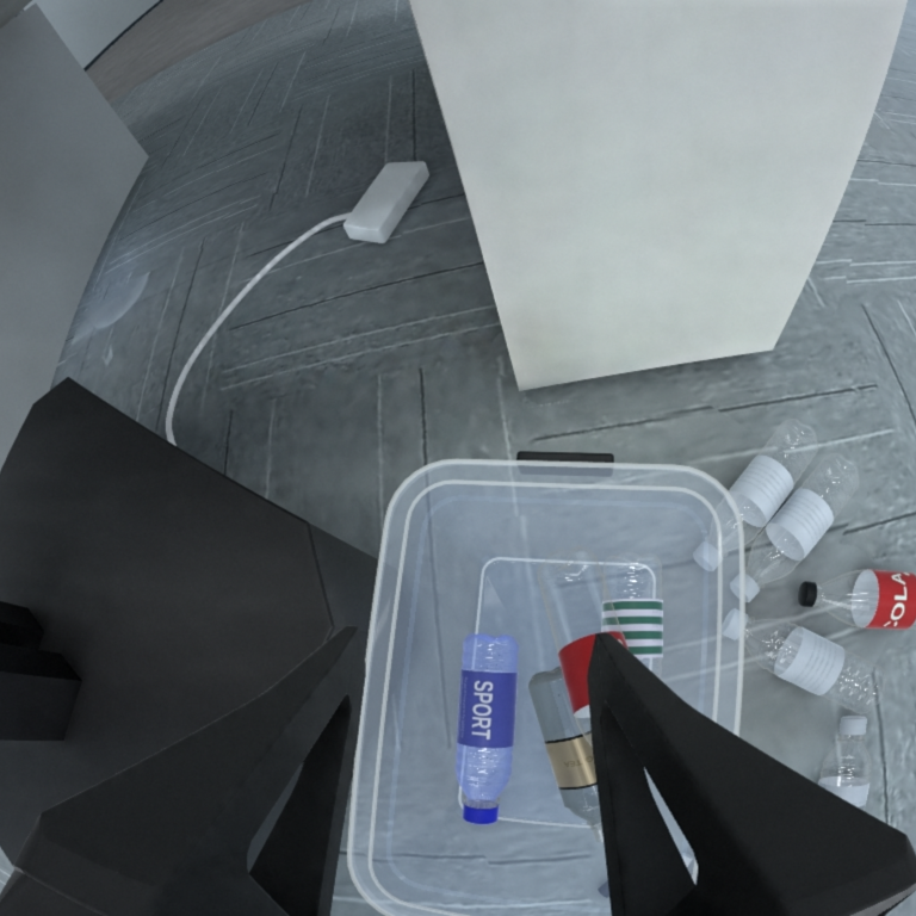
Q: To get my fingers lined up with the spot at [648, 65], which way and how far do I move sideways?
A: Should be 10 cm right.
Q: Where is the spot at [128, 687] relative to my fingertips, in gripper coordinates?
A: Go 33 cm left, 26 cm down and 16 cm forward.
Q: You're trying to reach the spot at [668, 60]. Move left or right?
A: That's right.
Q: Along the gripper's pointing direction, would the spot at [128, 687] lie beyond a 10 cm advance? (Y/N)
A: Y
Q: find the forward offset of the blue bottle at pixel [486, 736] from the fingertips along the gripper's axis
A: Roughly 23 cm ahead of the tips.
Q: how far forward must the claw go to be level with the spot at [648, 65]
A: About 25 cm along the axis.
